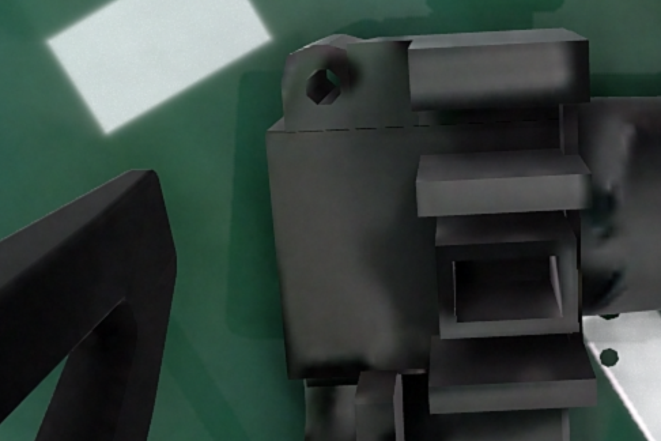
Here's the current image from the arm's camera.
- axial distance tip to pixel (393, 76): 1 cm
- finger-to-pixel (369, 159) gap: 2 cm
- pixel (393, 76) horizontal side vs hand: left
